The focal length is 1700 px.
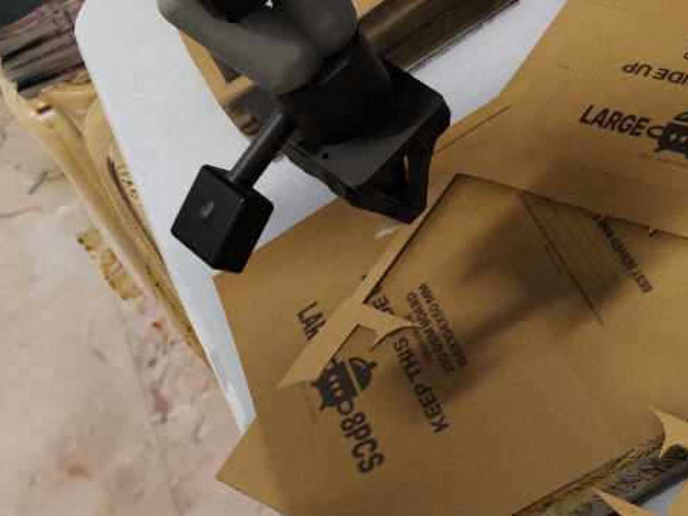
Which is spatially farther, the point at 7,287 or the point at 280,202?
the point at 7,287

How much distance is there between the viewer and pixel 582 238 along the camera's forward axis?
959mm

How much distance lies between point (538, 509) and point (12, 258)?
1767 millimetres

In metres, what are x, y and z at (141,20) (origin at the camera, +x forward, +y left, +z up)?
(1.363, 0.163, 0.190)

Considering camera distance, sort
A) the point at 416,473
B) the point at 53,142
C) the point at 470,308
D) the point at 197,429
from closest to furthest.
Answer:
1. the point at 416,473
2. the point at 470,308
3. the point at 53,142
4. the point at 197,429

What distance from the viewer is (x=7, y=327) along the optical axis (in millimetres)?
2430

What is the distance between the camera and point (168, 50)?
132.0 cm

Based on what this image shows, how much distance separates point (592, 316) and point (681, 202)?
0.271 feet

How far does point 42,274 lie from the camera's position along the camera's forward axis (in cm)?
246.9

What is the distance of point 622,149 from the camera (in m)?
0.982

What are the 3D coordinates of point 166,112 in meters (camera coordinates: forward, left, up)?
(1.272, 0.132, 0.109)

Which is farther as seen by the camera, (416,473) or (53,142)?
(53,142)

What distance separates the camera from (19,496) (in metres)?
2.207

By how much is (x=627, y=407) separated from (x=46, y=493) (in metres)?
1.432

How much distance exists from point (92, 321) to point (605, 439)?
1.561m

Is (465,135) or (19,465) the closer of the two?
(465,135)

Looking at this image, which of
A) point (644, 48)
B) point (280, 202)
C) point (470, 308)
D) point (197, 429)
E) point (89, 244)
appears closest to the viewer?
point (470, 308)

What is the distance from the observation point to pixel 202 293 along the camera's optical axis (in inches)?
44.50

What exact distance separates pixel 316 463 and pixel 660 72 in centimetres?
31.1

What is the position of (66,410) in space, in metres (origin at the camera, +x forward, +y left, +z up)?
(2.266, 0.370, -0.203)

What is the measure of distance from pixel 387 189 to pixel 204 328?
0.215 metres

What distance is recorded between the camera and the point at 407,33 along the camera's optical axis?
1156mm

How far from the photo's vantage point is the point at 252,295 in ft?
3.467
